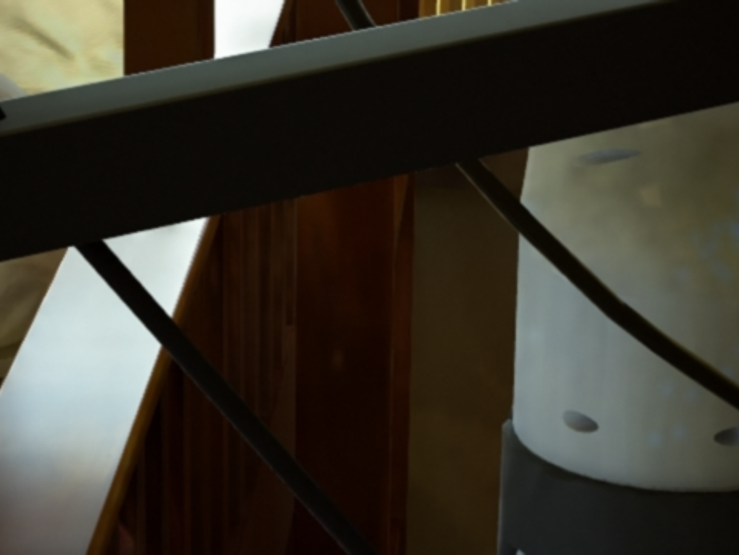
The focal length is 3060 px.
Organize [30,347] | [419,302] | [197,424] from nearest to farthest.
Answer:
[30,347], [197,424], [419,302]

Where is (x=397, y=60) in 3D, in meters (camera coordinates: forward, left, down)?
(0.561, -0.005, -0.040)

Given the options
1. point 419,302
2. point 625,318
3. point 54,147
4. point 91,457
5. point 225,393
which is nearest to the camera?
point 54,147

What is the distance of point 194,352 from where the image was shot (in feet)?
1.868

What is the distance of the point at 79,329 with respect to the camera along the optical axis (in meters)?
1.317

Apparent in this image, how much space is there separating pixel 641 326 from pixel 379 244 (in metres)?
1.013

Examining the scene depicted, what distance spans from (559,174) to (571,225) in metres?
0.025

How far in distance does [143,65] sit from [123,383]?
0.929ft

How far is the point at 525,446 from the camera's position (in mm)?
1041

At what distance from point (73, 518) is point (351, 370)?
2.595 feet

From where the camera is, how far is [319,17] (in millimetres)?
1839

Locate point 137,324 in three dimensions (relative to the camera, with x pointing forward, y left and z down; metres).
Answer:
(1.324, 0.100, 0.020)

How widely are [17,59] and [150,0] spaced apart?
1.928ft

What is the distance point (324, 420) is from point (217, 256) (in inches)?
6.95

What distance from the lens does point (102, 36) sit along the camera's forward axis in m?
2.094

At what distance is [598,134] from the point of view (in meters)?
1.027

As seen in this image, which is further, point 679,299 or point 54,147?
point 679,299

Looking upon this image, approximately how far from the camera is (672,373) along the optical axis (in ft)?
3.258

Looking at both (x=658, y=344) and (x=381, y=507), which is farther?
(x=381, y=507)

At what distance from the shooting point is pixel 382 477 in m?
1.935

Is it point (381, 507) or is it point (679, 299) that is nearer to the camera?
point (679, 299)

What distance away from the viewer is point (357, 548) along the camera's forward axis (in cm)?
59.9

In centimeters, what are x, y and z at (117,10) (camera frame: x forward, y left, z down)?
(216.4, 17.8, -18.9)
